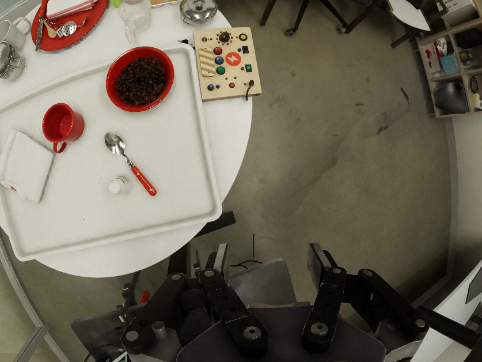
required lateral move for pixel (178, 168) - left
pixel (178, 168) along-axis offset from fingertips - 0.393m
sideways and up-down gripper shift to pixel (278, 290) - right: 0.050m and down: 0.284m
pixel (165, 199) offset from gripper (L/R) - left: 0.227m
pixel (278, 290) approach depth from the fingertips - 0.318m
